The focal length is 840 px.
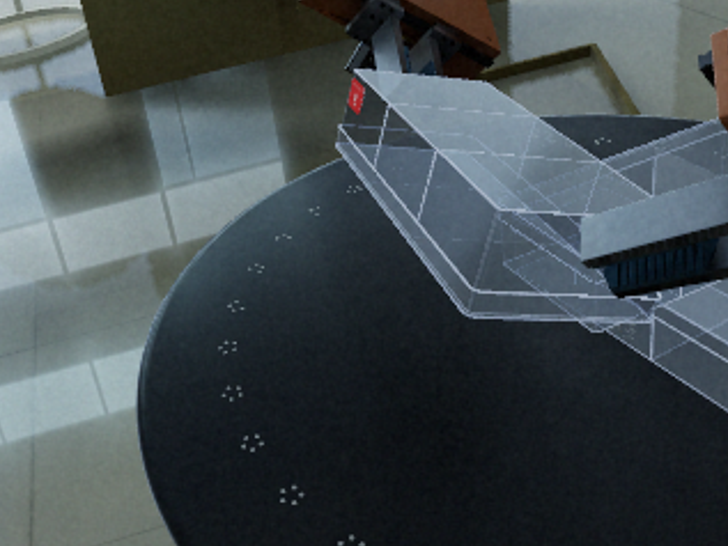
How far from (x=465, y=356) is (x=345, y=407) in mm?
98

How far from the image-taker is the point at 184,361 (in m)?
0.674

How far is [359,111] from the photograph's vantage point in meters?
0.528

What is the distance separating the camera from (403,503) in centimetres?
54.9

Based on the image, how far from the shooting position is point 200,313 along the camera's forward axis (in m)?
0.724

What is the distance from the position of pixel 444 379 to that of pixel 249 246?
257 mm

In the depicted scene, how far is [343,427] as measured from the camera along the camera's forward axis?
0.603 meters

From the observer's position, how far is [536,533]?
0.527 metres

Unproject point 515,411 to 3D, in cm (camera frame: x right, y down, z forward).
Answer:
(9.6, 8.8, 60.4)

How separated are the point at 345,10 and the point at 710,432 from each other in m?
0.364

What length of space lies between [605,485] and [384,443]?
13.4cm

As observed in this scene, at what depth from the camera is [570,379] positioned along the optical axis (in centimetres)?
62.5

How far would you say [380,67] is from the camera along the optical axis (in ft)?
1.921

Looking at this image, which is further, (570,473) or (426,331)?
(426,331)

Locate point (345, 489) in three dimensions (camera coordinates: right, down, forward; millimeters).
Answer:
(-15, 133, 560)

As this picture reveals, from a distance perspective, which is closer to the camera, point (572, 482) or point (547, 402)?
point (572, 482)
